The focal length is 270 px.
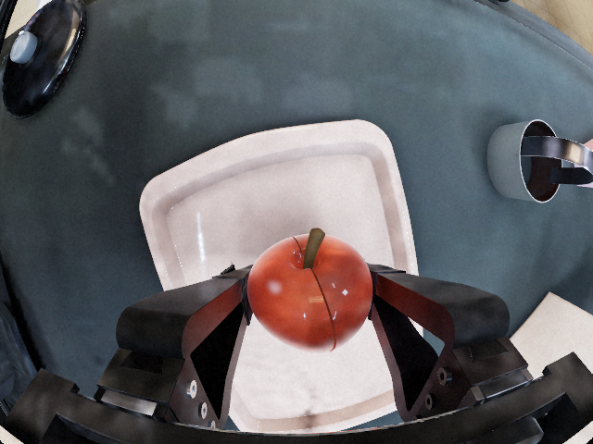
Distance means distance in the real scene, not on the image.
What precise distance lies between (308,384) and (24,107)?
308 millimetres

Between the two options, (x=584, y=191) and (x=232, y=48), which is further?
(x=584, y=191)

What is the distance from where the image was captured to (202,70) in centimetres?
13.8

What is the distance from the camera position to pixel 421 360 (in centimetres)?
8.3

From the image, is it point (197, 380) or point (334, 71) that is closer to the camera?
point (197, 380)

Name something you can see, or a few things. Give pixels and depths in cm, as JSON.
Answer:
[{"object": "red toy fruit", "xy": [313, 277], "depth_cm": 9.1}, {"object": "metal container", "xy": [504, 158], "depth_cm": 13.5}, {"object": "black round pot lid", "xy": [45, 65], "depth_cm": 11.5}]

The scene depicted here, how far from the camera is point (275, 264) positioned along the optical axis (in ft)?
0.325

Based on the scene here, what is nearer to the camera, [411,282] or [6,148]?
[411,282]

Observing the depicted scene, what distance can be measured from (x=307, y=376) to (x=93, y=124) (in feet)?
0.757

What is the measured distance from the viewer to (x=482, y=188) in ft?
0.516

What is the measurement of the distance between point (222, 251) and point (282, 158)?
0.063 metres

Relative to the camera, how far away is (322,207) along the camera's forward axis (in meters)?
0.152

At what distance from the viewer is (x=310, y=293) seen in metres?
0.088

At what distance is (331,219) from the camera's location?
154 mm

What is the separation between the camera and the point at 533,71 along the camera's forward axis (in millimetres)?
143

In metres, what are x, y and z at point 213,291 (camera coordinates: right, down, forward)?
(-0.027, 0.022, 0.082)

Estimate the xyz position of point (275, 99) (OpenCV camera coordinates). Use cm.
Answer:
(-1.2, -7.0, 14.4)

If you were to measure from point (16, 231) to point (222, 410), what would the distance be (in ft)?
0.785
